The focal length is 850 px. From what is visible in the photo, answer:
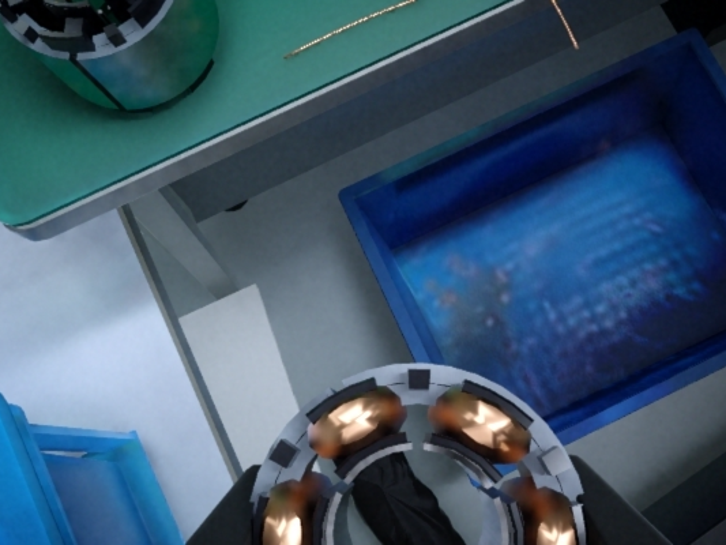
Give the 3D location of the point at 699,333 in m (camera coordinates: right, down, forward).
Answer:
(0.413, 0.074, 1.048)

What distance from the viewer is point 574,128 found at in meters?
1.04

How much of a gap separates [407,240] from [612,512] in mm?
995

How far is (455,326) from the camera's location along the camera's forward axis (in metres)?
1.06

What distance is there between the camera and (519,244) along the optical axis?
3.534 ft

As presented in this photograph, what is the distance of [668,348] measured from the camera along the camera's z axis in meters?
1.04

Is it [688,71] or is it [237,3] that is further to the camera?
[688,71]

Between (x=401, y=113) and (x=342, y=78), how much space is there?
79.8 cm

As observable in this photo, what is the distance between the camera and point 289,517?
0.285ft

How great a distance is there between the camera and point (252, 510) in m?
0.09

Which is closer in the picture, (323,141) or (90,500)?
(90,500)

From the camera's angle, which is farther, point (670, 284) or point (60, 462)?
point (670, 284)

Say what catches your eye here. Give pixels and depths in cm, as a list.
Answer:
- blue tray [582,285]: 106.4 cm

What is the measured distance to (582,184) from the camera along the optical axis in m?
1.09

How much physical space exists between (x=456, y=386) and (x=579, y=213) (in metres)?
1.03

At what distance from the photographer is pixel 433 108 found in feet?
3.30

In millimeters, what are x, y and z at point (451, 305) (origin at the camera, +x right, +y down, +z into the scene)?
(111, 42, 1065)

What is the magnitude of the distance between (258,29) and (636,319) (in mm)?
943
